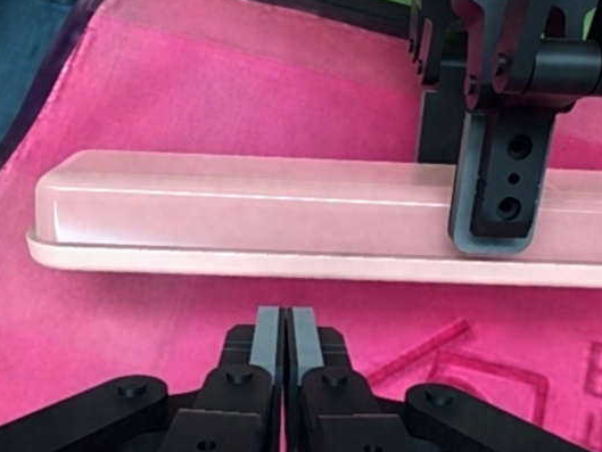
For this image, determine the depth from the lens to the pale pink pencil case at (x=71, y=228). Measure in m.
~0.17 m
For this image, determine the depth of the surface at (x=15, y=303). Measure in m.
~0.21 m
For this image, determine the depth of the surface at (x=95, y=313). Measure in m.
~0.21 m
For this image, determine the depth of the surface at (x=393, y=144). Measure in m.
~0.24 m
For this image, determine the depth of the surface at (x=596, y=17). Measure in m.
~0.13 m
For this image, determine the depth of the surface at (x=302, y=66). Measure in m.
~0.25 m
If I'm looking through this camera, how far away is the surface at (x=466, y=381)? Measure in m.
~0.21 m
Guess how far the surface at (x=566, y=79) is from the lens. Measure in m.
~0.13 m
